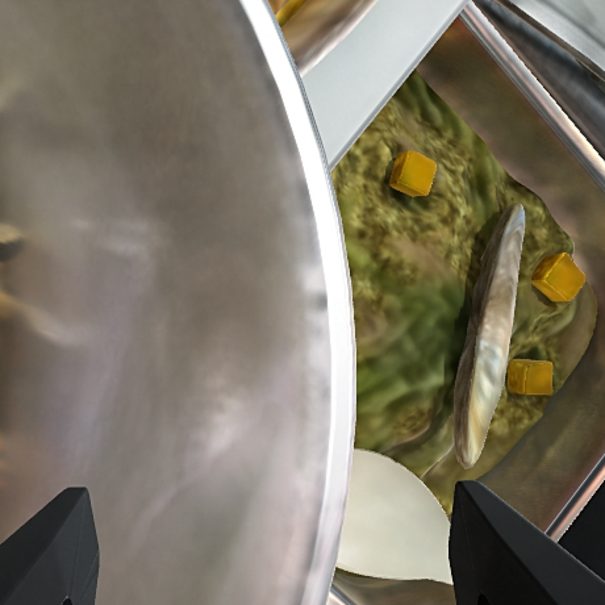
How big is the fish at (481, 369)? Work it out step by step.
Actual size ≈ 13.4 cm
Edges: (463, 467), (514, 203)
Apparent size = sqrt((514 - 463)^2 + (467 - 203)^2) = 269 px
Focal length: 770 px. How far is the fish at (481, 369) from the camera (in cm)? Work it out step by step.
Depth = focal length * actual size / apparent size = 770 * 13.4 / 269 = 38.4 cm
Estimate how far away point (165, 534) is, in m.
0.178
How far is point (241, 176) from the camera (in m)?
0.153
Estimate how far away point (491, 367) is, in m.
0.350
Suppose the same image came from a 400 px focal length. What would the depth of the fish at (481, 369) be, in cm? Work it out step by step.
Depth = focal length * actual size / apparent size = 400 * 13.4 / 269 = 19.9 cm
